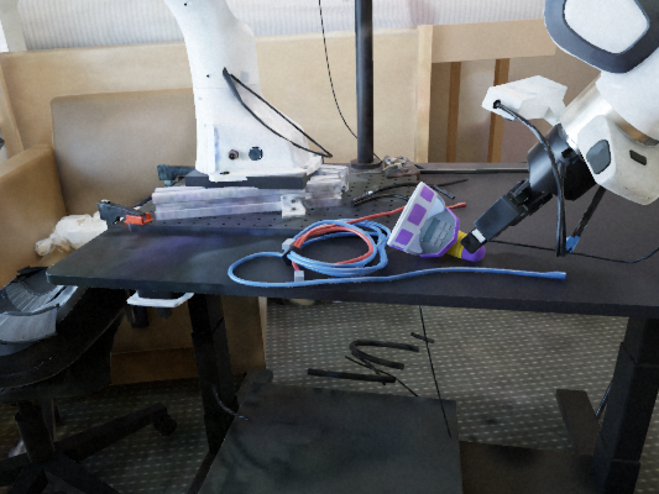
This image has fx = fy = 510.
So which is further, the toy at (439, 229) or pixel (644, 80)?
Given the toy at (439, 229) and pixel (644, 80), the farther one from the lens is the toy at (439, 229).
Guess how far pixel (238, 379) is from the lens.
The camera is separated from pixel (238, 379) by 1538 millimeters.
From this vantage point, how far off is pixel (456, 209)?
Along the camera's viewing axis, pixel (456, 209) is 854 millimeters out.
Range to pixel (200, 345)?
The distance from the camera to pixel (200, 345) comes out to 1041 millimeters.
What's the as-the-crow-flies distance from the toy at (439, 229) to pixel (238, 379)?
The distance of the toy at (439, 229) from pixel (238, 379) is about 1051 millimeters.
